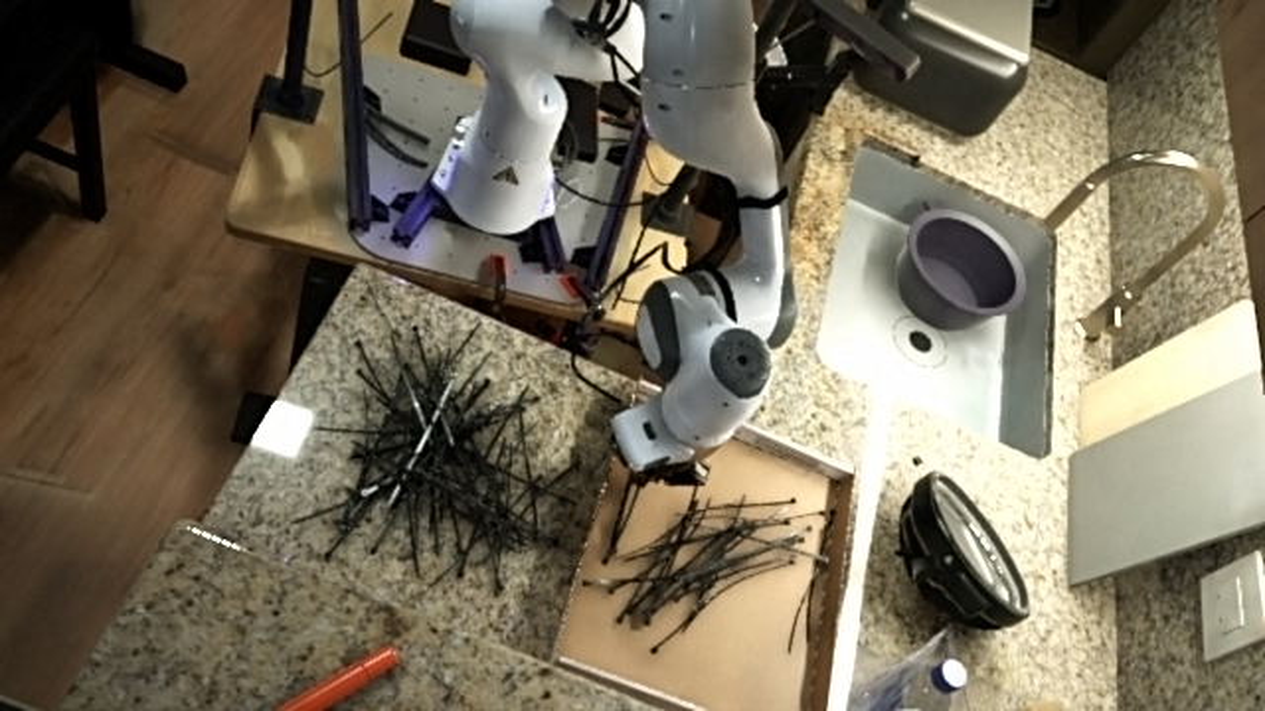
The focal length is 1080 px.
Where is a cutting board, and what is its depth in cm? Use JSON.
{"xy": [1186, 474], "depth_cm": 144.7}
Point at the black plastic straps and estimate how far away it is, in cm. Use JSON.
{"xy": [433, 423], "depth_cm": 132.5}
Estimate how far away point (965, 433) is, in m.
1.640
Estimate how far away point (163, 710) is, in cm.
97.7
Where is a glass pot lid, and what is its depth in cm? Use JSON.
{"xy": [981, 563], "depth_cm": 147.5}
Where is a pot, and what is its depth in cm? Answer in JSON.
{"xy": [987, 281], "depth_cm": 202.2}
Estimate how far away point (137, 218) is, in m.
2.373
